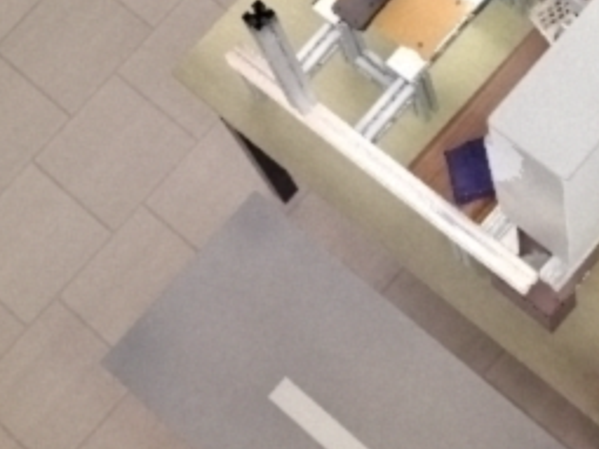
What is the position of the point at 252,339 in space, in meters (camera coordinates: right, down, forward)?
(-0.084, 0.206, 2.556)

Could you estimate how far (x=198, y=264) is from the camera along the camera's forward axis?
2.620m

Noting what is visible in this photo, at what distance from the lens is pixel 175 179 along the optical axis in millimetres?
3495

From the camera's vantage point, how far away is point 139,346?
2595mm

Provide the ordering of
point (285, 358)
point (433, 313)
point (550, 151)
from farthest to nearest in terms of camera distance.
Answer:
point (433, 313) → point (285, 358) → point (550, 151)

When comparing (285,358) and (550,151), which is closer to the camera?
(550,151)

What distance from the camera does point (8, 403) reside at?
11.179ft

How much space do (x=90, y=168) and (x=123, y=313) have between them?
0.391m

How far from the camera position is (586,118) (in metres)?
1.913

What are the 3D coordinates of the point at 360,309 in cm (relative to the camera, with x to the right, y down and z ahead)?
(10.9, 15.1, 253.2)

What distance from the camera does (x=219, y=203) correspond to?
3453 mm

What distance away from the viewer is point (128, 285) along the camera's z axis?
343.6 centimetres

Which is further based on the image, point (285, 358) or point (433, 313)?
point (433, 313)

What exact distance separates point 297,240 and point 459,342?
771mm

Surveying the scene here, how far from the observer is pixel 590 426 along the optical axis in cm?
311.3

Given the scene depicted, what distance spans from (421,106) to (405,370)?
0.470m

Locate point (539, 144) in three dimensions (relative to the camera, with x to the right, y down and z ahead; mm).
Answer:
(325, -108, 1915)

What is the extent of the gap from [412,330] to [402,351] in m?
0.041

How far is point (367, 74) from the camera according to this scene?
2.629 m

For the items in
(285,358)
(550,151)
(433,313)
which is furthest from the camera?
(433,313)

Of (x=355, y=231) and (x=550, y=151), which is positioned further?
(x=355, y=231)

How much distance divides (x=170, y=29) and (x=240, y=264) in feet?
3.905

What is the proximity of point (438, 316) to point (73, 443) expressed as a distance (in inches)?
35.34
